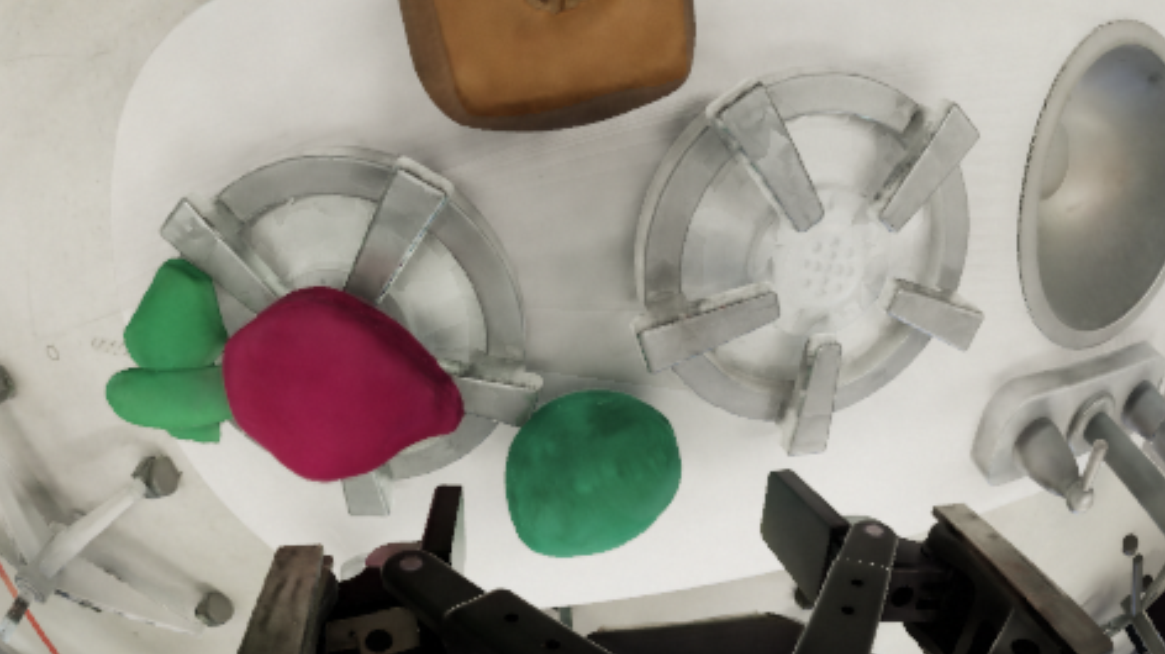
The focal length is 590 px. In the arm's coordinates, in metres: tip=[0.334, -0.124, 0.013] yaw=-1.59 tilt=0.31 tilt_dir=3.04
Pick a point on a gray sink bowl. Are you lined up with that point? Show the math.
Gray sink bowl: pixel (1079, 257)
Where the gripper would land: (593, 392)
Error right in the picture ≈ 0.288 m
Error up in the picture ≈ 0.049 m
Picture right, in the arm's axes = (cos(yaw), sin(yaw)) = (cos(-1.59), sin(-1.59)) = (-0.019, -1.000)
Picture up, in the arm's axes = (-sin(yaw), cos(yaw)) = (1.000, -0.019)
Move = error right * picture right + error up * picture up = 0.288 * (-0.019, -1.000) + 0.049 * (1.000, -0.019) = (0.044, -0.289) m
New position = tip + move = (0.334, -0.124) + (0.044, -0.289) = (0.378, -0.413) m
Length of the move = sqrt(0.044^2 + (-0.289)^2) = 0.292 m
Lined up (within 0.02 m)? 0.292 >= 0.02, so no
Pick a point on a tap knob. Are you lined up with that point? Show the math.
Tap knob: pixel (1055, 475)
Where the gripper would land: (593, 392)
Error right in the picture ≈ 0.222 m
Error up in the picture ≈ -0.029 m
Picture right, in the arm's axes = (cos(yaw), sin(yaw)) = (cos(-1.59), sin(-1.59)) = (-0.019, -1.000)
Picture up, in the arm's axes = (-sin(yaw), cos(yaw)) = (1.000, -0.019)
Move = error right * picture right + error up * picture up = 0.222 * (-0.019, -1.000) + (-0.029) * (1.000, -0.019) = (-0.033, -0.221) m
New position = tip + move = (0.334, -0.124) + (-0.033, -0.221) = (0.301, -0.345) m
Length of the move = sqrt((-0.033)^2 + (-0.221)^2) = 0.223 m
Lined up (within 0.02 m)? 0.223 >= 0.02, so no
